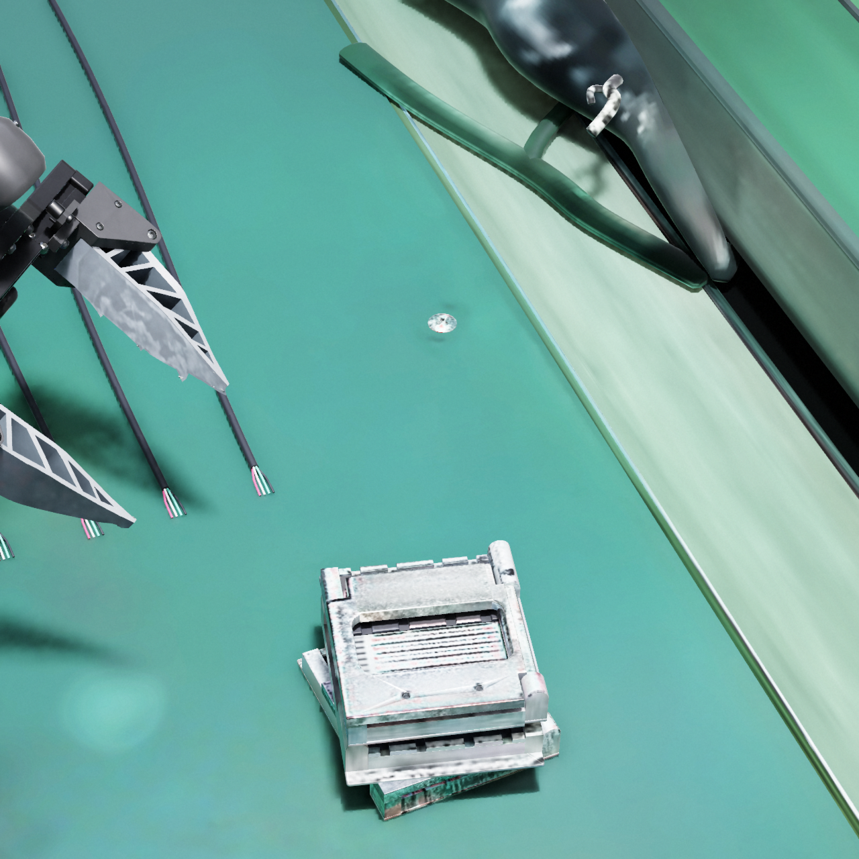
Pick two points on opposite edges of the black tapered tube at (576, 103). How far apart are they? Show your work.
True span ~ 9.0 cm
Edge pixels: (524, 181), (626, 30)
Apparent span = sqrt((626 - 524)**2 + (181 - 30)**2) = 182 px
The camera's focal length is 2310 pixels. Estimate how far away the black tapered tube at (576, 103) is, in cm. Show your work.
Depth = focal length * true span / apparent span = 2310 * 9.0 / 182 = 114.2 cm
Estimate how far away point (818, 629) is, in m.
0.95
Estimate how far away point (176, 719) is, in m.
0.90
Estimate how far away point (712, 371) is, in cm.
106.3
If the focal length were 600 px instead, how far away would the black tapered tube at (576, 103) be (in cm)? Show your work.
Depth = focal length * true span / apparent span = 600 * 9.0 / 182 = 29.7 cm
